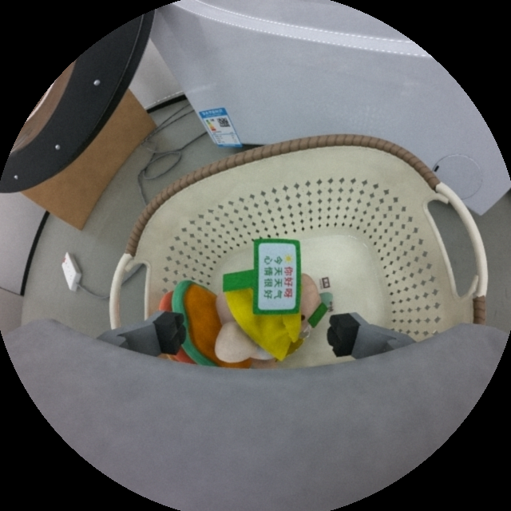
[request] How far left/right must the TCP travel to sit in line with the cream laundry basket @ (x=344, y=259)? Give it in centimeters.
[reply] 12.3 cm right
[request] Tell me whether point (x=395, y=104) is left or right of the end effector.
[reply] right
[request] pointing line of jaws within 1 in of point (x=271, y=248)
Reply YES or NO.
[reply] NO
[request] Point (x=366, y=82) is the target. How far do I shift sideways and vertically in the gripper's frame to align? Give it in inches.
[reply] 5.1 in right, 9.3 in up
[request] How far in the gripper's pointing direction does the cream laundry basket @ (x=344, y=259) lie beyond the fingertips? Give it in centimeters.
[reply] roughly 15.0 cm
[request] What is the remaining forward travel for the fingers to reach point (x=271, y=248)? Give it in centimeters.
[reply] roughly 4.2 cm
